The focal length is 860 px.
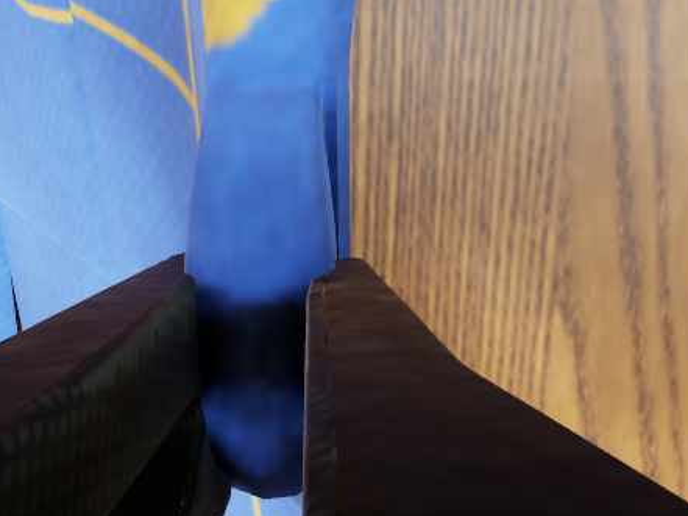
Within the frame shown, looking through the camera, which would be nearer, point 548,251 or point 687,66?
point 687,66

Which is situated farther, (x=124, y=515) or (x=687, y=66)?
(x=687, y=66)

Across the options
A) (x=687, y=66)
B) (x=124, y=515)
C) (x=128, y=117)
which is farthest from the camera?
(x=687, y=66)

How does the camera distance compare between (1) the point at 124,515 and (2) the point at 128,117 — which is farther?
(2) the point at 128,117

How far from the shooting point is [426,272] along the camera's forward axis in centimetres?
25.8

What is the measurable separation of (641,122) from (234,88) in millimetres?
179

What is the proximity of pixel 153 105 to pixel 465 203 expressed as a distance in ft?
0.439

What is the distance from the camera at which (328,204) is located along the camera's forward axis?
75mm

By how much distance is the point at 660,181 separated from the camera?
0.764 ft

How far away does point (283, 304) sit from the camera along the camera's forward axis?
0.069 meters

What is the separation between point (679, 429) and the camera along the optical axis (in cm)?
25.8

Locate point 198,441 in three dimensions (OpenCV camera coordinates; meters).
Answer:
(-0.012, 0.016, 0.074)

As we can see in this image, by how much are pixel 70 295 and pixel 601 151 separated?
144 millimetres

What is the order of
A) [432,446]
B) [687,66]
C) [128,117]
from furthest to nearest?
1. [687,66]
2. [128,117]
3. [432,446]

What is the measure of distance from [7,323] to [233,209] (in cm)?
22.3

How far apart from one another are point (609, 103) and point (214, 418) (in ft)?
0.602

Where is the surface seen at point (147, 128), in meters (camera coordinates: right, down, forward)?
(-0.031, -0.020, 0.135)

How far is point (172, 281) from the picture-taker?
71 mm

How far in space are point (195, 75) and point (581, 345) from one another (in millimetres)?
183

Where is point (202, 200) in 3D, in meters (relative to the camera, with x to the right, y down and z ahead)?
(-0.012, -0.005, 0.071)

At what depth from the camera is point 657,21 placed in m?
0.219

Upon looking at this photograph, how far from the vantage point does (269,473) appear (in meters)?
0.077

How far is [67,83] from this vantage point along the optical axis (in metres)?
0.163
